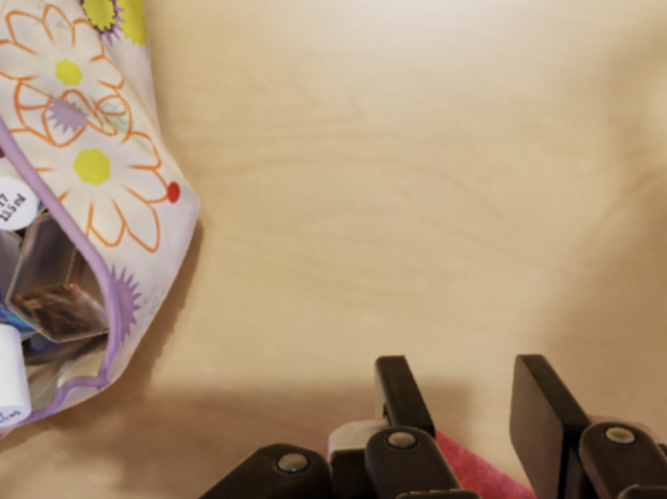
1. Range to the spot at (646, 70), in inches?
From the viewpoint of this photo, the spot at (646, 70) is 11.9 inches away.
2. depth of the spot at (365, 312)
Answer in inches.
Along the camera's viewing axis, the spot at (365, 312) is 12.6 inches out.
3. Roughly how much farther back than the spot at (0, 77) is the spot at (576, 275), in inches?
The camera's distance to the spot at (576, 275) is greater than its distance to the spot at (0, 77) by 3.6 inches.
